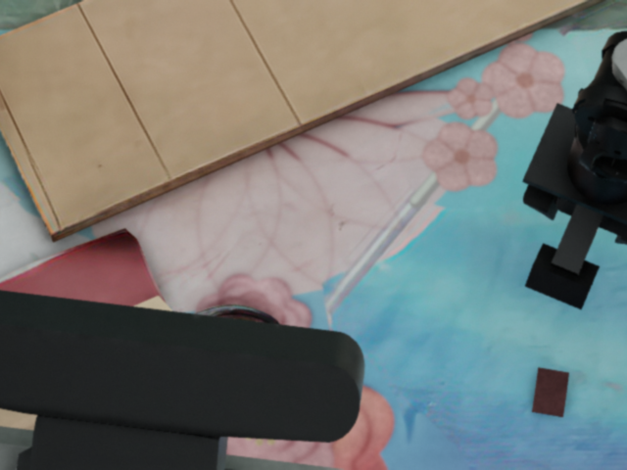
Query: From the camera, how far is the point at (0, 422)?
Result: Around 1.46 meters.
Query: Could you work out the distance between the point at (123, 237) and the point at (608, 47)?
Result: Around 0.44 meters.
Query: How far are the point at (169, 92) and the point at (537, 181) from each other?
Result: Around 0.34 meters.
